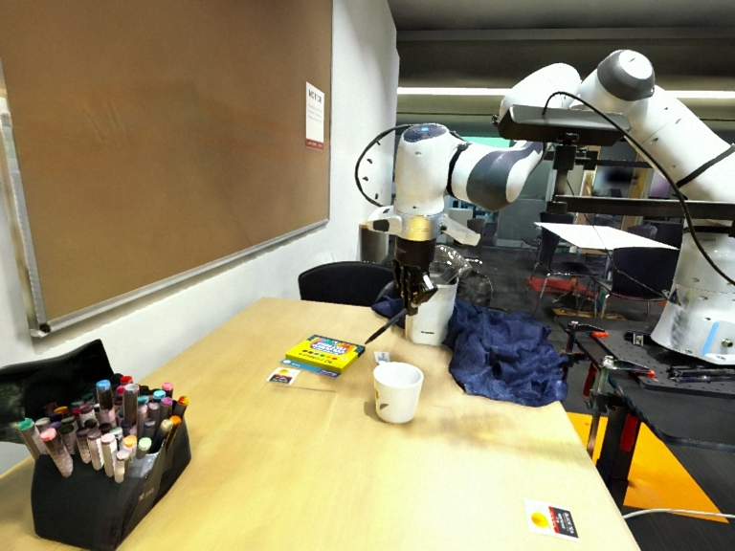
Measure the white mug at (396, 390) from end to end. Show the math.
Actual span ≈ 11.9 cm
Opposite edges: (395, 423), (398, 362)
Span in the image = √((398 − 395)² + (423 − 362)²) = 61 px
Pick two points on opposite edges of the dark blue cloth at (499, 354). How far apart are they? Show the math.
Actual span ≈ 30.3 cm
Opposite edges: (441, 342), (560, 367)
Span in the image = √((560 − 441)² + (367 − 342)²) = 122 px
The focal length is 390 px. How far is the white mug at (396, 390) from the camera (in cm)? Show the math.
Distance from the camera = focal length × actual span / span in the image = 390 × 11.9 / 61 = 76.1 cm
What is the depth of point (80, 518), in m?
0.473
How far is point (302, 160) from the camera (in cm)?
181.0
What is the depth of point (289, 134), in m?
1.625
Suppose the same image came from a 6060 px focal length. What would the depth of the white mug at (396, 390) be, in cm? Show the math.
Distance from the camera = focal length × actual span / span in the image = 6060 × 11.9 / 61 = 1182.2 cm
